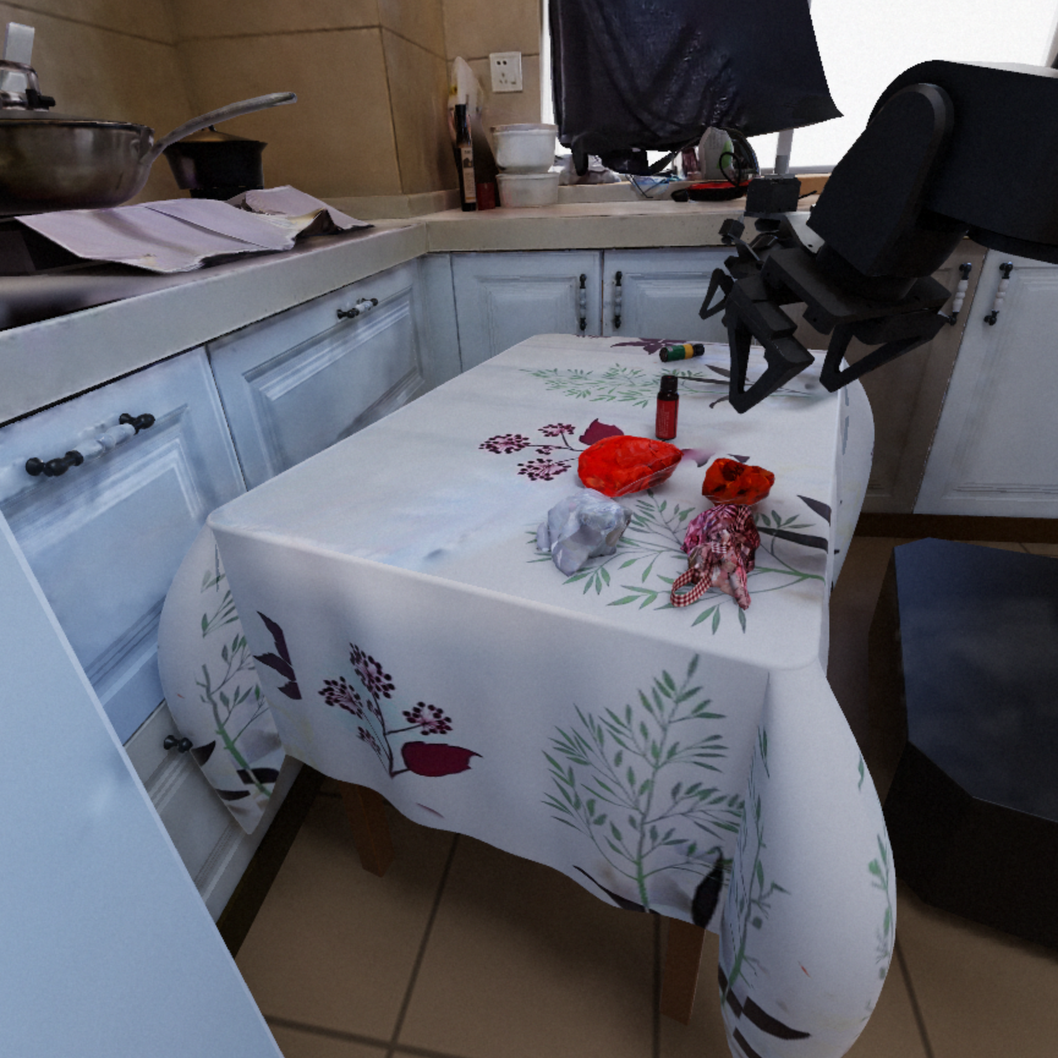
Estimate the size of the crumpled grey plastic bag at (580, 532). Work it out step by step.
Real span ≈ 6.4 cm
Opposite edges: (548, 515), (616, 551)
Span in pixels = sqrt((616 - 548)^2 + (551 - 515)^2) = 77 px
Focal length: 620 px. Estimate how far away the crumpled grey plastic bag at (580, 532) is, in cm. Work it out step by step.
Distance = focal length * real span / span in pixels = 620 * 6.4 / 77 = 51.5 cm
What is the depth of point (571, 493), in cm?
61.5
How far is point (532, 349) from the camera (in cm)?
112.0
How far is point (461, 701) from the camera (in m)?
0.534
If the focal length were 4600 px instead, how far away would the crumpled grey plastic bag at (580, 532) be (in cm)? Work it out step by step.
Distance = focal length * real span / span in pixels = 4600 * 6.4 / 77 = 382.3 cm
